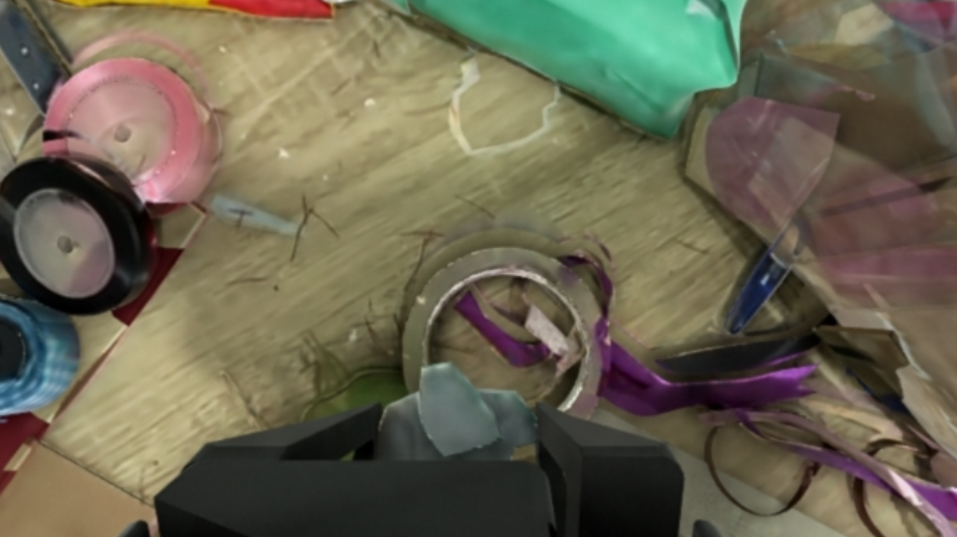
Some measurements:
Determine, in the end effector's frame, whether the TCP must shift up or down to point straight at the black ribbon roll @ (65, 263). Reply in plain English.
The gripper should go up.
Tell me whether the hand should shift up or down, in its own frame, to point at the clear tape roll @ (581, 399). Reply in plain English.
It's down.
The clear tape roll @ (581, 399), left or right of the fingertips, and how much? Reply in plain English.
My estimate is 5.2 cm right.
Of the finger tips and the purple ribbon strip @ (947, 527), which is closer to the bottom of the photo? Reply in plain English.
The purple ribbon strip @ (947, 527) is nearer the bottom of the photo than the finger tips.
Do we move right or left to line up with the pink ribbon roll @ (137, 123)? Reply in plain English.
left
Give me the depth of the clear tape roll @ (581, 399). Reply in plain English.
24.7 cm.
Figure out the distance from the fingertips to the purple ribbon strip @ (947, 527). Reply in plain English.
Distance is 22.5 cm.
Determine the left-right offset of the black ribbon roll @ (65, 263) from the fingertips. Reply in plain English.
18.1 cm left, more or less.
